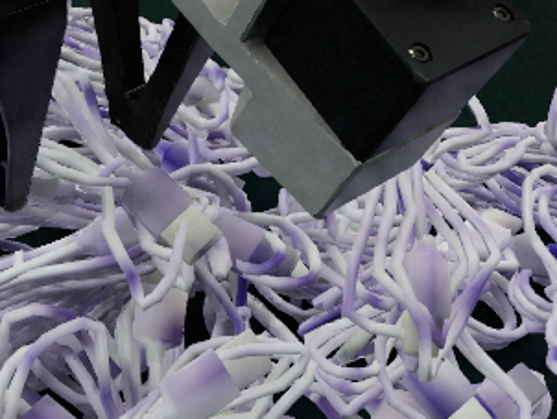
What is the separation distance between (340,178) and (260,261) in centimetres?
10.8

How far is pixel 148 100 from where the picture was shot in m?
0.302

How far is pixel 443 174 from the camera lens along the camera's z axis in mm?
379

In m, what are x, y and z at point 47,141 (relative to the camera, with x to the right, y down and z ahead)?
(-0.063, -0.019, 0.314)

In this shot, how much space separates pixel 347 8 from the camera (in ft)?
0.608

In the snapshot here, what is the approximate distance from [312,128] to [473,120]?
272 millimetres

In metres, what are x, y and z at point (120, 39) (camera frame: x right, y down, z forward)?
(-0.042, -0.045, 0.305)

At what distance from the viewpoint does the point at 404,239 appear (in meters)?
0.298

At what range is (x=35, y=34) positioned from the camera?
9.09 inches

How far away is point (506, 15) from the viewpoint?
0.645 feet

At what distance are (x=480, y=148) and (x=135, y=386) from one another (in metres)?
0.143

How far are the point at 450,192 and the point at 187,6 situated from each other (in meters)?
0.130

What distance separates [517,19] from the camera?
7.73 inches

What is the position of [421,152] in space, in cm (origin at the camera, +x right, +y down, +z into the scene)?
(2.7, -1.1, 22.3)

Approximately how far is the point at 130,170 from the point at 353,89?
0.122 meters

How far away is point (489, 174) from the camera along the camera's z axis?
0.368 m

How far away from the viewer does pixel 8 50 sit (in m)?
0.229
